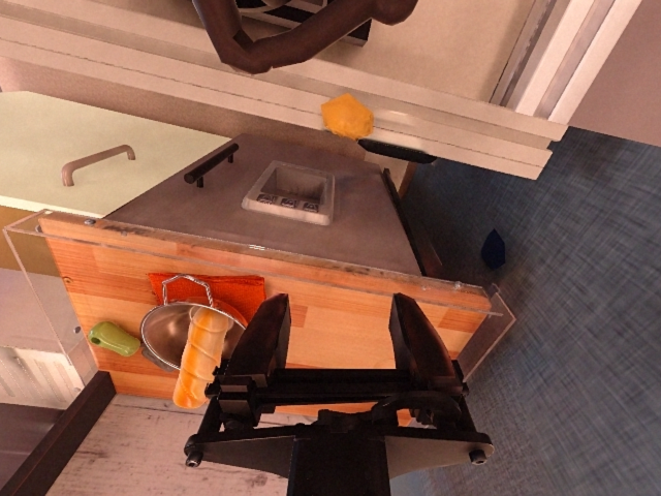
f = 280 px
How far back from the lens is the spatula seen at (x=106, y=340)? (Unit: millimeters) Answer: About 271 millimeters.
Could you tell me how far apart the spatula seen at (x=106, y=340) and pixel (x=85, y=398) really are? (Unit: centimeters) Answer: About 9.0 centimeters.
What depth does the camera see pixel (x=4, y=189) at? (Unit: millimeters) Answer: About 309 millimeters.
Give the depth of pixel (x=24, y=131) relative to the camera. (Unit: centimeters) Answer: About 44.2 centimeters.
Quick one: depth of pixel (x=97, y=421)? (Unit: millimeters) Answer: About 325 millimeters.
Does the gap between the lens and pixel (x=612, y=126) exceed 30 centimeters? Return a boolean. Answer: True
